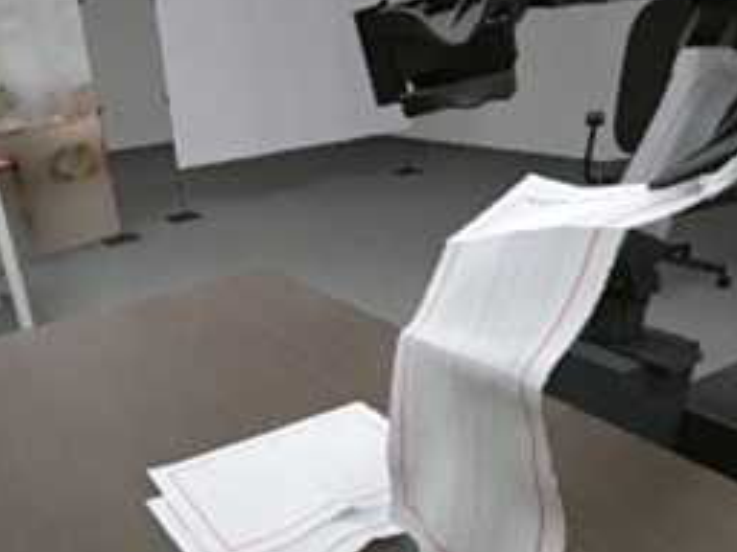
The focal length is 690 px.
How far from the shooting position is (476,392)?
0.337 m

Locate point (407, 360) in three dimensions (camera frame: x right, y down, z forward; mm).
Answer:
(20, 55, 425)

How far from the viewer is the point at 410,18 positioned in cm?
63.3

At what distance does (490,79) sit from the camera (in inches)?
25.09

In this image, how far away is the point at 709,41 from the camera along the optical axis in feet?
2.893

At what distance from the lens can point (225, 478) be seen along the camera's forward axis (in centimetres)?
62.9

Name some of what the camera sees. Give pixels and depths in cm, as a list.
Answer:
- white document sheet (476, 455): 34.2 cm

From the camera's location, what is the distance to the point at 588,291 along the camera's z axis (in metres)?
0.285

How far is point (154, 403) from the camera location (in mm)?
787

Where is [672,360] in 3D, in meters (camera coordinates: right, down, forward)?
(0.345, 0.111, 0.869)

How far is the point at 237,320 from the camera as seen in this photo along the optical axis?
1.039m
